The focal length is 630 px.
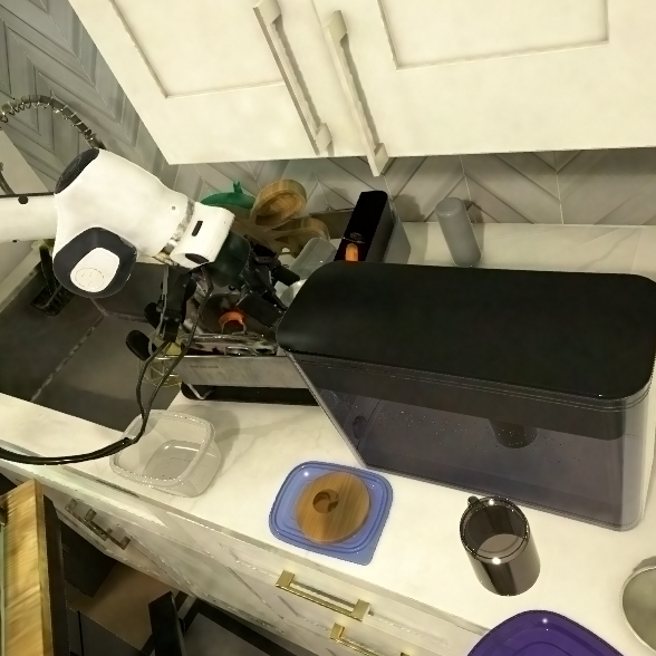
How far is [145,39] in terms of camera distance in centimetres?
66.8

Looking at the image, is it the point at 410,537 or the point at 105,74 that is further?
the point at 105,74

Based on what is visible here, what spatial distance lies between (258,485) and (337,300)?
0.34 m

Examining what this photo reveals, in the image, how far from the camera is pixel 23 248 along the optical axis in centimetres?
163.4

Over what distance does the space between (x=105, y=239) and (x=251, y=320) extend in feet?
1.01

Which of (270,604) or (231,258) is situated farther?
(270,604)

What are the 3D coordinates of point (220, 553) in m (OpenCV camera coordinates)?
(-0.177, 0.372, 1.034)

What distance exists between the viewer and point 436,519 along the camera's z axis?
750mm

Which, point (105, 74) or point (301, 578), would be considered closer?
point (301, 578)

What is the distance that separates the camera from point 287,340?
0.67 metres

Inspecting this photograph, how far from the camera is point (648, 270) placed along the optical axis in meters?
0.89

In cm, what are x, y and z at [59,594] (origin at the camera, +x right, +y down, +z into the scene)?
(-51.0, 50.6, 119.1)

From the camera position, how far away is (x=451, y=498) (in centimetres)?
76.2

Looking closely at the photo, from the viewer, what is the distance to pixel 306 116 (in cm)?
60.6

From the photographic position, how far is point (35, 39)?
4.104 ft

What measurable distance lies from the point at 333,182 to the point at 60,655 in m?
0.97

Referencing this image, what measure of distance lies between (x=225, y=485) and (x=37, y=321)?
952mm
